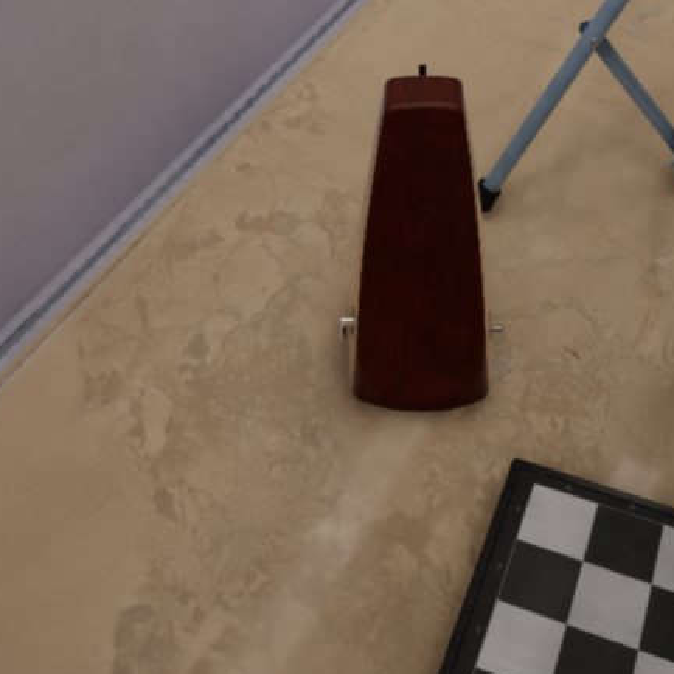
the camera and the brown wooden metronome at 413,154 more than 10 inches apart? (Y/N)
=> Y.
What depth does the camera see the surface at 278,184 at in inches? Reply in plain English.
=> The camera is 27.4 inches from the surface at 278,184.
Which is the more distant of the surface at 646,216 and the surface at 233,531? Reply in plain English.
=> My answer is the surface at 646,216.
What is the depth separation between the surface at 468,660 and the surface at 277,263, the farther of the two in inches? Reply in plain English.
=> My estimate is 8.3 inches.
How far from the camera would you say the surface at 218,595 is in inches? Reply in plain English.
=> 19.1 inches.
